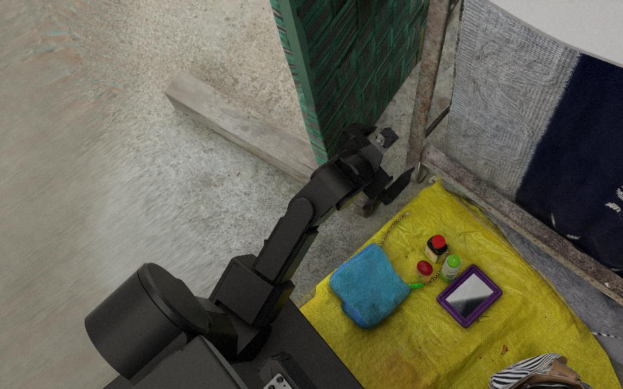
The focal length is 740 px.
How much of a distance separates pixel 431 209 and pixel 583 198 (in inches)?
16.96

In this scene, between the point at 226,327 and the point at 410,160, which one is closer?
the point at 226,327

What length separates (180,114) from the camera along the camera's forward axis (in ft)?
5.940

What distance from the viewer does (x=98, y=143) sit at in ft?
5.918

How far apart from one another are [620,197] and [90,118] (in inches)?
48.87

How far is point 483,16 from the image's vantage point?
972mm

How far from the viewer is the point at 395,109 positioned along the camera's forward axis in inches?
70.01

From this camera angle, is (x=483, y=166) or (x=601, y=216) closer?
(x=601, y=216)

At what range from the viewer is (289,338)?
53.77 inches

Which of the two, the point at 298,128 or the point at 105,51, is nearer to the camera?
the point at 298,128

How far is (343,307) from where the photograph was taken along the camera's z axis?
1.598 meters

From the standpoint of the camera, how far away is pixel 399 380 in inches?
60.97

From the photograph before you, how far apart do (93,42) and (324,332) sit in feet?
3.148

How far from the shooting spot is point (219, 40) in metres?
1.882

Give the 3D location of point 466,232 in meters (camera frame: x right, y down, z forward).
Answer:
(0.344, 0.085, 1.645)

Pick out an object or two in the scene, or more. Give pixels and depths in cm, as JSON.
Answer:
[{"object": "purple framed mirror", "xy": [475, 293], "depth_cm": 159.6}, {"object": "white green cylindrical container", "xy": [447, 272], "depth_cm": 154.1}, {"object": "black bottle", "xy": [431, 253], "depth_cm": 159.1}, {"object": "grey wooden plank", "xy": [253, 130], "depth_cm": 169.1}, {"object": "blue towel", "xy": [373, 285], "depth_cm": 158.7}]

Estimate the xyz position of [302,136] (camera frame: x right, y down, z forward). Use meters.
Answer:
(-0.021, -0.139, 1.765)

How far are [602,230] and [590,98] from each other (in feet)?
1.360
